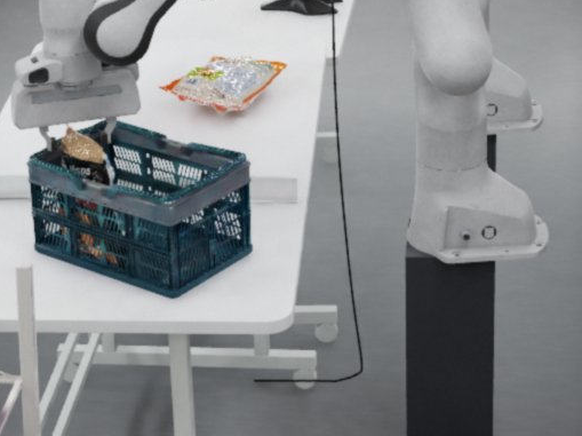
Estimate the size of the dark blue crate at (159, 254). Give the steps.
True size ~ 36.1 cm
Edge pixels: (28, 179), (250, 236)
Apparent size = sqrt((250 - 28)**2 + (236 - 179)**2) = 229 px
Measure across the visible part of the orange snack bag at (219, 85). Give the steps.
True size ~ 19.5 cm
Edge pixels: (165, 85), (268, 85)
Apparent size = 268 - 165 = 103 px
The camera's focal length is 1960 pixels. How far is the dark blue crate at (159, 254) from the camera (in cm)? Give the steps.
Depth = focal length * true size / apparent size = 1960 * 36.1 / 229 = 309.0 cm
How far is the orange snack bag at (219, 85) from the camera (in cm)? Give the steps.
Depth = focal length * true size / apparent size = 1960 * 19.5 / 103 = 371.1 cm
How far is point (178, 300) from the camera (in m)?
2.991
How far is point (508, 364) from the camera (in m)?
4.265
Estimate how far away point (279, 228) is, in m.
3.204
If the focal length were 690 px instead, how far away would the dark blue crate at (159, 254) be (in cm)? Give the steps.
Depth = focal length * true size / apparent size = 690 * 36.1 / 229 = 108.8 cm
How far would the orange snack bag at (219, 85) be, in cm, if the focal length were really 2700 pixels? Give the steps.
Depth = focal length * true size / apparent size = 2700 * 19.5 / 103 = 511.2 cm
